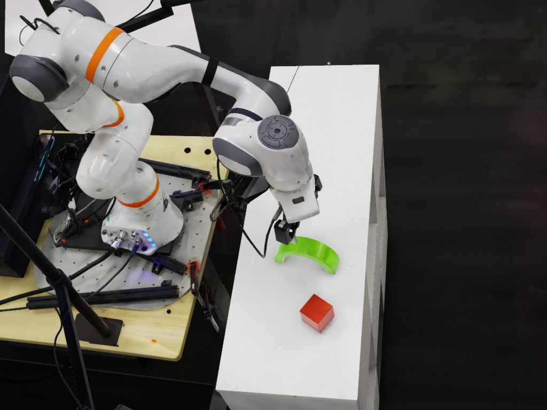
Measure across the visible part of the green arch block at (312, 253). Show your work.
Actual size ≈ 14.2 cm
Edge pixels: (278, 246), (340, 260)
Size in the image = √((340 − 278)² + (260 − 246)²) = 64 px
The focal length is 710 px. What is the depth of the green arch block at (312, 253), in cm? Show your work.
Depth = focal length × actual size / size in the image = 710 × 14.2 / 64 = 157.5 cm
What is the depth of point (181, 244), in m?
1.900
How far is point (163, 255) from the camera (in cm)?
186.0
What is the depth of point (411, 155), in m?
2.853
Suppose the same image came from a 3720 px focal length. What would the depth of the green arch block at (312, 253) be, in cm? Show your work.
Depth = focal length × actual size / size in the image = 3720 × 14.2 / 64 = 825.4 cm
